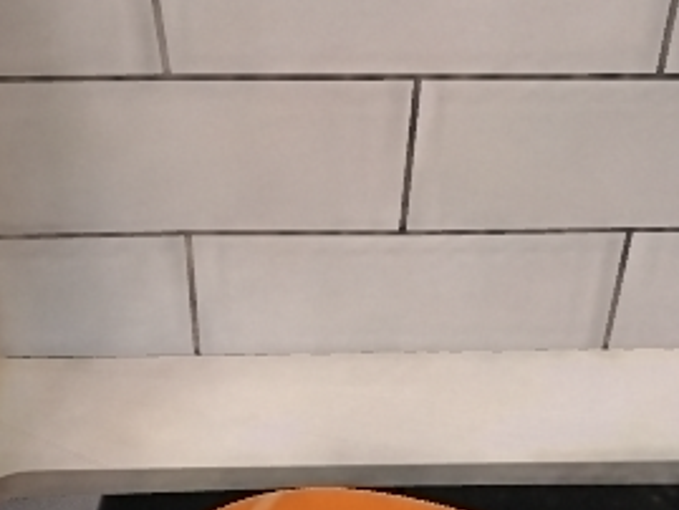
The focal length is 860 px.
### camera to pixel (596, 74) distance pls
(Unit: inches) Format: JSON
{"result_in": 6.6}

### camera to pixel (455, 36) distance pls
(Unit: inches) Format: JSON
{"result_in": 6.4}

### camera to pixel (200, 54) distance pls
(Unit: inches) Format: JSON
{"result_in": 6.5}

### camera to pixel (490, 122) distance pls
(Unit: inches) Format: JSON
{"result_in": 6.8}

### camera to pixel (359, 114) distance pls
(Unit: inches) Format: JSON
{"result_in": 6.8}

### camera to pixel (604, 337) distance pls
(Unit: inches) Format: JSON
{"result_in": 8.2}

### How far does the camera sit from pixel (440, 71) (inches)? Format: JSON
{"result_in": 6.6}

